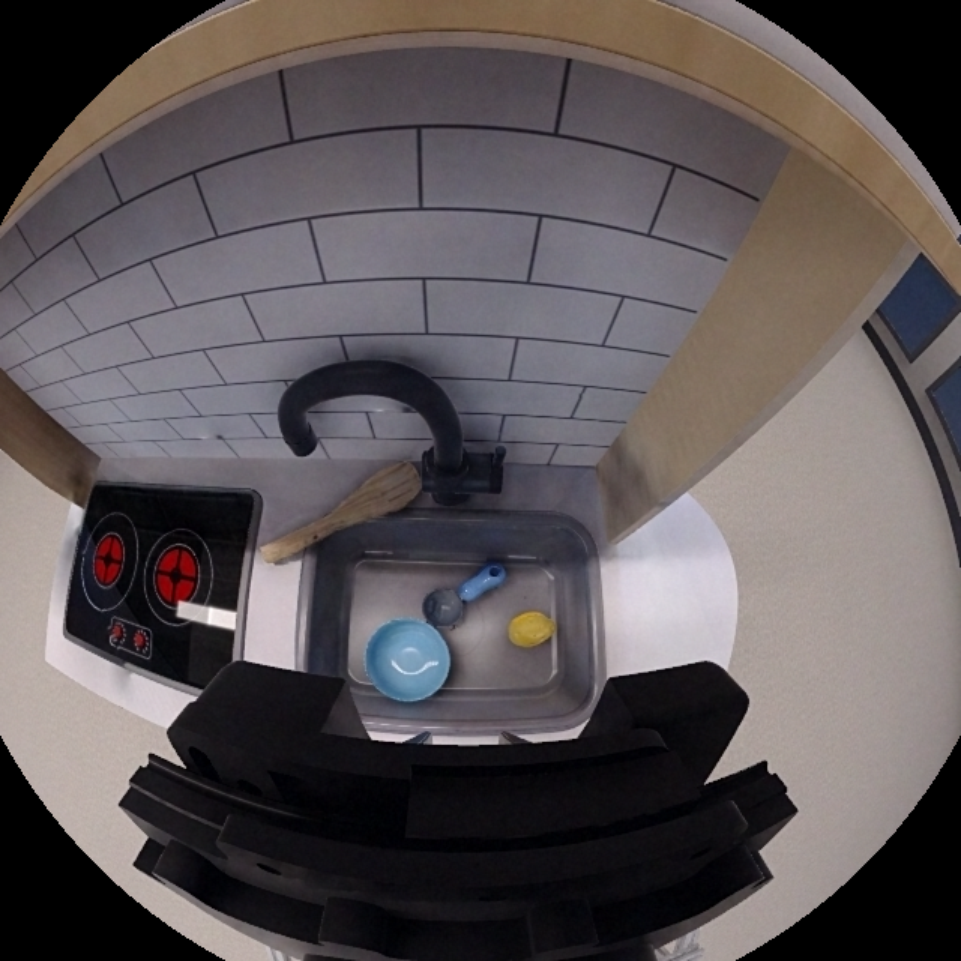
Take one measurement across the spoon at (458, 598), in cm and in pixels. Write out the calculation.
Actual size ≈ 8.0 cm
Edge pixels: (424, 616), (505, 576)
Apparent size = sqrt((505 - 424)^2 + (616 - 576)^2) = 90 px
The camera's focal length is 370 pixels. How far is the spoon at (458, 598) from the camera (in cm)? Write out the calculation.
Depth = focal length * actual size / apparent size = 370 * 8.0 / 90 = 32.9 cm
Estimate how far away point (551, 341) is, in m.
0.194
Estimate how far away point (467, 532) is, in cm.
30.5
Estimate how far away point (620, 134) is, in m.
0.088
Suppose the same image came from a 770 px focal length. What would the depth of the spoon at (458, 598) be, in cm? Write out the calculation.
Depth = focal length * actual size / apparent size = 770 * 8.0 / 90 = 68.4 cm
